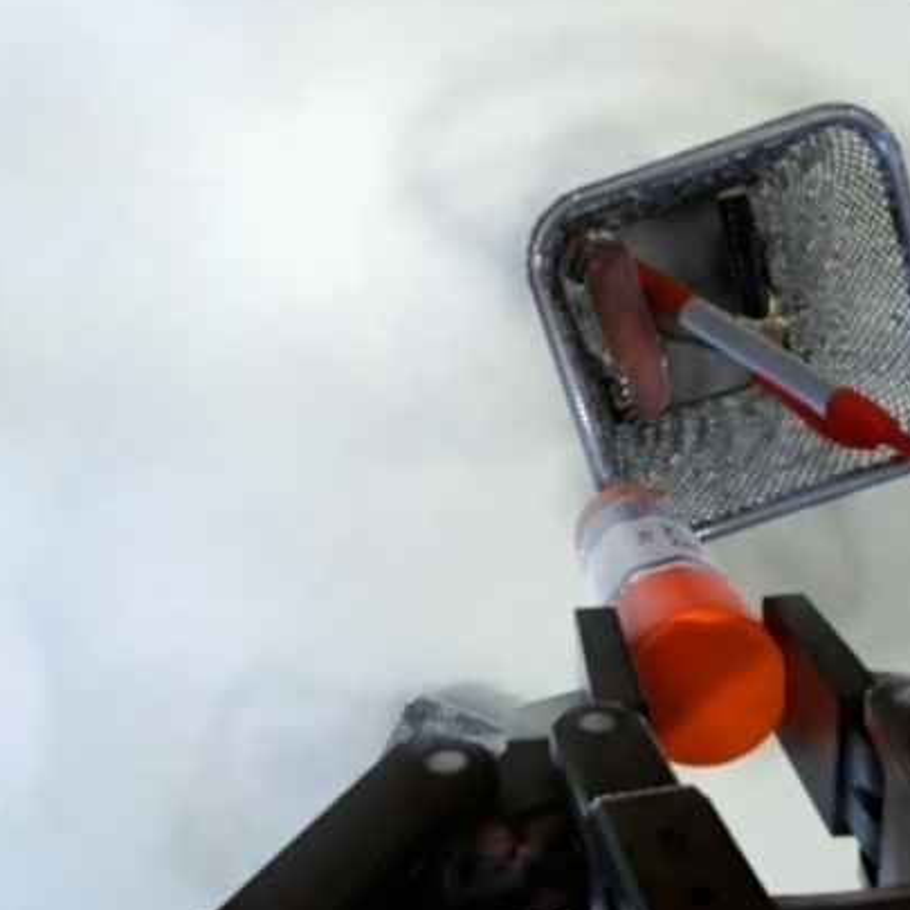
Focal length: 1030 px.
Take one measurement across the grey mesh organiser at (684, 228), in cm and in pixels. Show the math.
Actual size ≈ 9.9 cm
Edge pixels: (691, 148), (810, 507)
Size in pixels = √((810 − 691)² + (507 − 148)²) = 378 px
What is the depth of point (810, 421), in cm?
29.4
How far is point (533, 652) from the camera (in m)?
0.409
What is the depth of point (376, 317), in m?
0.370
